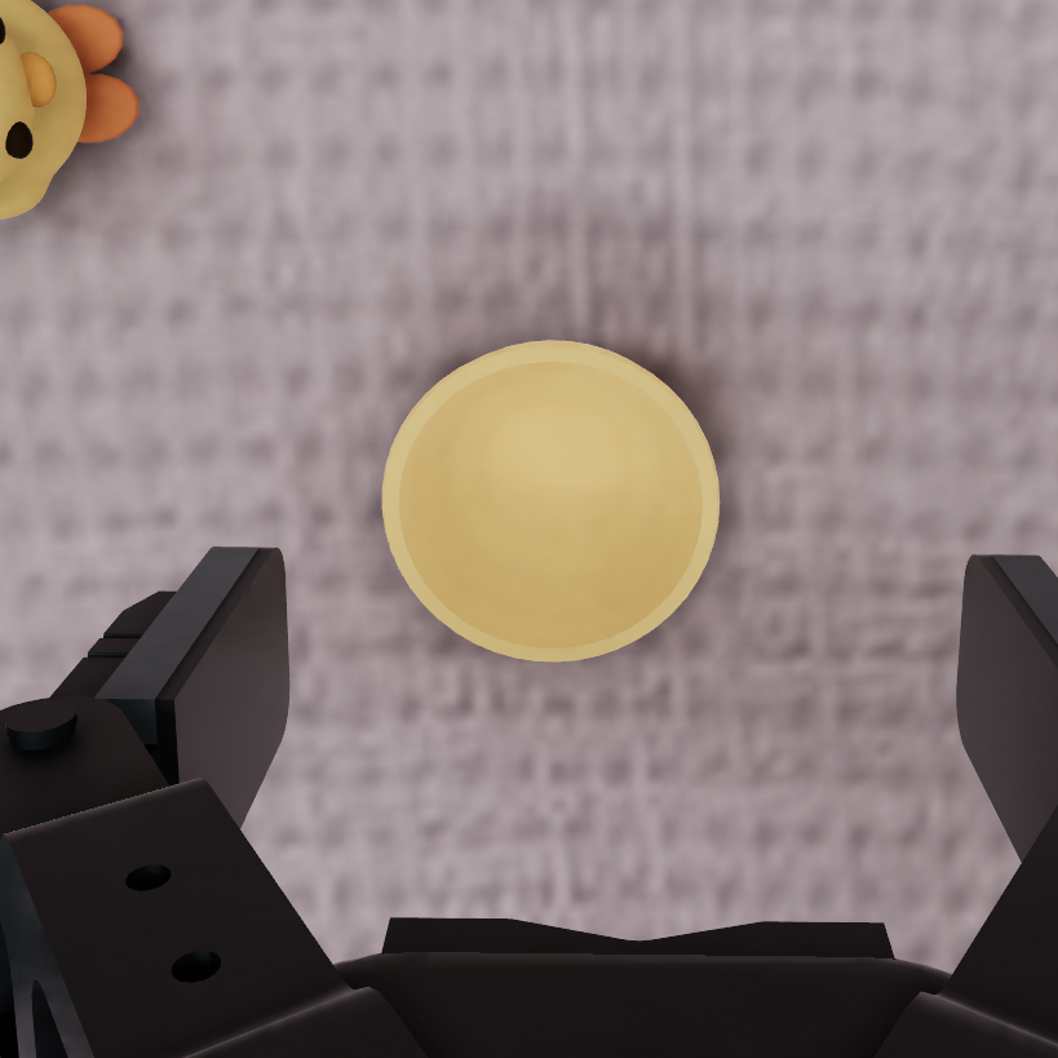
To grasp the yellow bowl, the gripper must open about 4.9 centimeters.
The z-distance from the camera to the yellow bowl is 21.9 centimeters.
